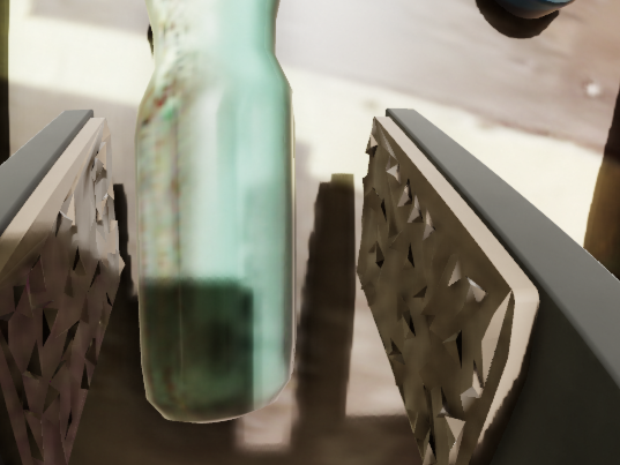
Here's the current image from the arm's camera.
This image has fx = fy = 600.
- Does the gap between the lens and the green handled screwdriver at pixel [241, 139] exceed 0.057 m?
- yes
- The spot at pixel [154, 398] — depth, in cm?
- Looks like 9.1 cm.
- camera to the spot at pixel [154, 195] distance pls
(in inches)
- 3.4 in from the camera.
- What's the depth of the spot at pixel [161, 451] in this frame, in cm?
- The depth is 11.0 cm.
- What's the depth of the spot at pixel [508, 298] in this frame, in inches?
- I'd estimate 1.6 in.
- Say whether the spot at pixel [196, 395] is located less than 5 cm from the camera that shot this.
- no
